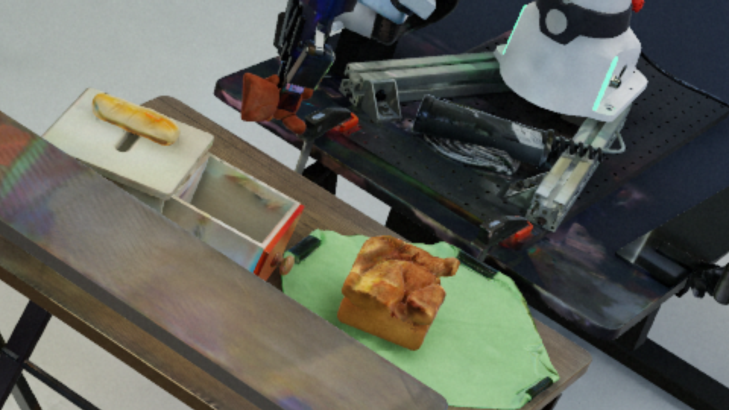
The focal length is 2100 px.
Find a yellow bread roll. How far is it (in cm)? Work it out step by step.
Pixel: (145, 128)
Endpoints: (92, 101), (178, 136)
Span in the image = √((178 - 92)² + (136 - 101)²) = 93 px
Physical span ≈ 10.0 cm
Distance from the camera = focal length × physical span / span in the image = 2100 × 10.0 / 93 = 225.8 cm
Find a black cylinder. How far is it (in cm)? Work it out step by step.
Pixel: (438, 114)
Endpoints: (500, 172), (514, 121)
Span in the image = √((514 - 500)² + (172 - 121)²) = 53 px
Physical span ≈ 6.8 cm
Distance from the camera = focal length × physical span / span in the image = 2100 × 6.8 / 53 = 269.4 cm
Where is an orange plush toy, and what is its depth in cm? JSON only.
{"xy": [268, 97], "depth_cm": 219.4}
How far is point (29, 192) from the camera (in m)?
2.06
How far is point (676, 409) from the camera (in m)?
3.67
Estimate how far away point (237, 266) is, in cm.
205.7
